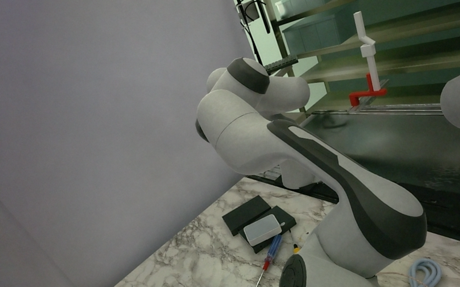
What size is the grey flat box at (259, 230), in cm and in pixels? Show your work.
Real size ~ 10.3 cm
Endpoints: (247, 237), (278, 222)
Apparent size = sqrt((278 - 247)**2 + (237 - 222)**2) = 34 px
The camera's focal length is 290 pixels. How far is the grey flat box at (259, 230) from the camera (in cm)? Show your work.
Depth = focal length * real size / apparent size = 290 * 10.3 / 34 = 87.9 cm
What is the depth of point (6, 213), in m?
0.773
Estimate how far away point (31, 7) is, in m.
0.807
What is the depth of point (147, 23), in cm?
100.5
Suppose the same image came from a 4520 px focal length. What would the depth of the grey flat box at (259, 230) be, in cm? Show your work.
Depth = focal length * real size / apparent size = 4520 * 10.3 / 34 = 1369.3 cm
